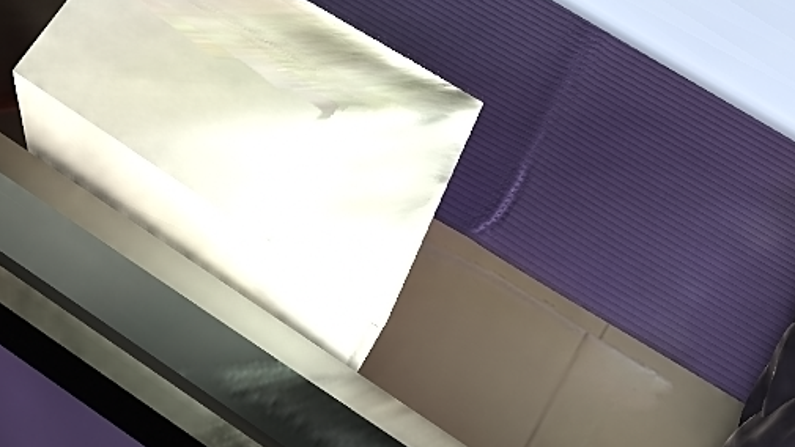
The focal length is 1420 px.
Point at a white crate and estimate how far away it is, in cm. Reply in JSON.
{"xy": [180, 49], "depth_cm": 132.3}
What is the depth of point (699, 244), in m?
1.647
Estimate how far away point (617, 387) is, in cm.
158.9
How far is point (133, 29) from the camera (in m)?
1.330
